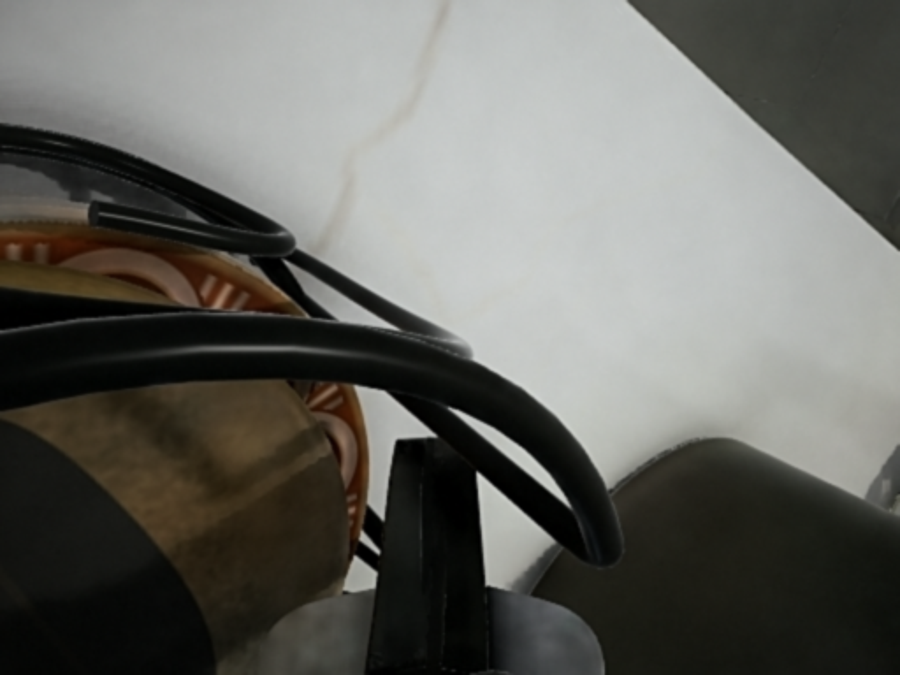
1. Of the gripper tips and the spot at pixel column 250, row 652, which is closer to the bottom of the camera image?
The spot at pixel column 250, row 652.
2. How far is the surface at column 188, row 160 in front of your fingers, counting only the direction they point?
0.030 m.
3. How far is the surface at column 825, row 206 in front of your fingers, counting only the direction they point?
0.150 m.
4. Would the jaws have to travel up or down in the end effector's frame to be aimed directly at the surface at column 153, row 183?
Up.
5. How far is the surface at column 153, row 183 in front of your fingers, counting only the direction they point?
0.012 m.
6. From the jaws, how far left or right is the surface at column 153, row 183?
Left: 0.036 m.
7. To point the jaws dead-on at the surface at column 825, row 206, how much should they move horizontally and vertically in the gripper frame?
Right: 0.121 m / down: 0.017 m.
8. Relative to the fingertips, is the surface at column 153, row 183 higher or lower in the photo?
Higher.
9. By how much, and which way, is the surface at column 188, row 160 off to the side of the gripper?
Left: 0.037 m.
